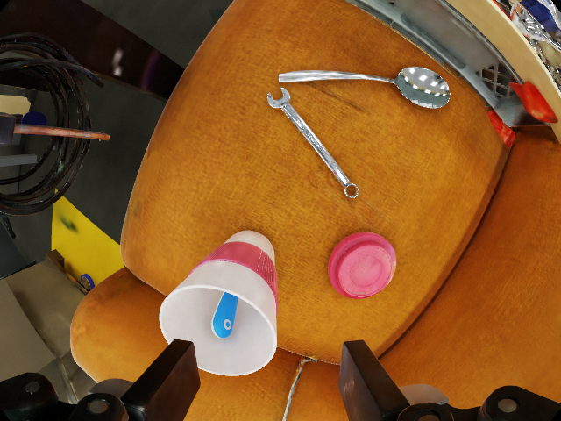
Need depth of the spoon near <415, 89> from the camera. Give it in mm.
Depth: 254 millimeters.
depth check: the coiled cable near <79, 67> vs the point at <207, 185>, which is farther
Looks like the point at <207, 185>.
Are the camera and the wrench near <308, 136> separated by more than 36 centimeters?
no
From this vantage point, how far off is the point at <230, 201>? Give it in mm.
Somewhere near 303 millimeters.
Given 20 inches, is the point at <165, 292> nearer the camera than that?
yes
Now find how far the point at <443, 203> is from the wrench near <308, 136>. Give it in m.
approx 0.218 meters
